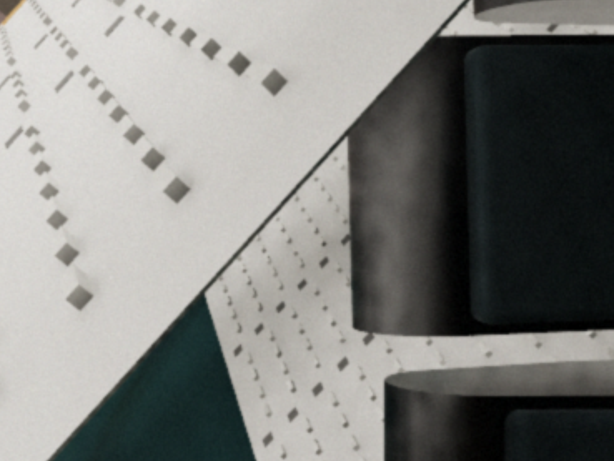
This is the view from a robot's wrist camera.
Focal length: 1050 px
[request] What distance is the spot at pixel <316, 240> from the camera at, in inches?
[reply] 13.6 in
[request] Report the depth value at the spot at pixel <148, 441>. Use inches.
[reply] 14.4 in
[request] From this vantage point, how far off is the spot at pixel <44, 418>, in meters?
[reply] 0.064 m
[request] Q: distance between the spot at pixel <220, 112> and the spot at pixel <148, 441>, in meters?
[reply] 0.303 m
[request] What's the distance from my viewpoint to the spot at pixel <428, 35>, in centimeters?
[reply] 5.9 cm
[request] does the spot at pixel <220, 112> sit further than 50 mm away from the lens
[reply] yes
